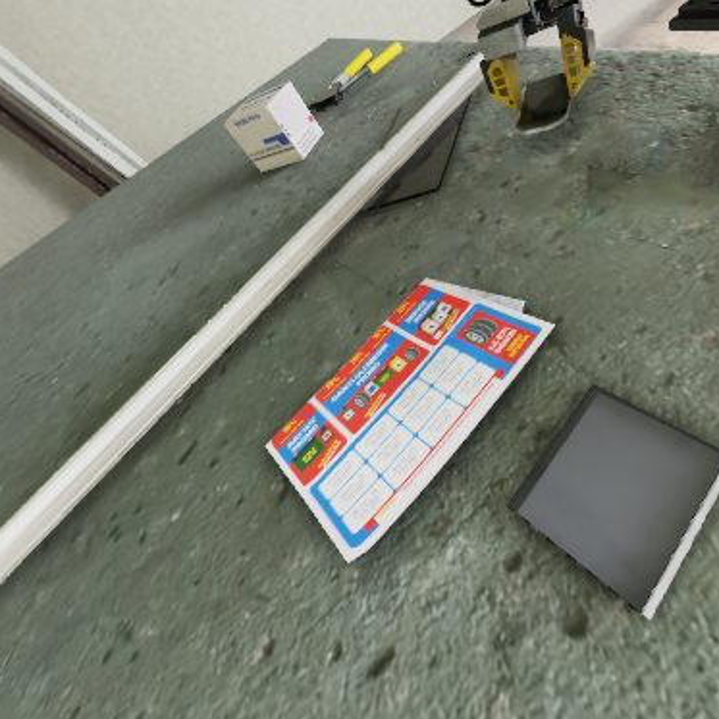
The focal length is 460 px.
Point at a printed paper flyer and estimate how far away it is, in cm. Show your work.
Pixel: (365, 417)
Edges: (309, 506), (500, 295)
Size in pixels = sqrt((500 - 309)^2 + (506 - 295)^2) = 285 px
Physical size ≈ 21.8 cm
Distance from the camera = focal length * physical size / size in pixels = 460 * 21.8 / 285 = 35.2 cm
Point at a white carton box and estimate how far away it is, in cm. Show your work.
Pixel: (265, 122)
Edges: (252, 96), (295, 161)
Size in pixels = sqrt((295 - 252)^2 + (161 - 96)^2) = 78 px
Physical size ≈ 14.3 cm
Distance from the camera = focal length * physical size / size in pixels = 460 * 14.3 / 78 = 84.3 cm
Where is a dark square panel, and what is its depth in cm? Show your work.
Pixel: (629, 469)
Edges: (574, 560), (654, 416)
Size in pixels = sqrt((654 - 574)^2 + (560 - 416)^2) = 165 px
Physical size ≈ 9.1 cm
Distance from the camera = focal length * physical size / size in pixels = 460 * 9.1 / 165 = 25.4 cm
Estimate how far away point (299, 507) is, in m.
0.343
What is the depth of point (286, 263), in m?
0.557
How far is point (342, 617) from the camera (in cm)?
27.7
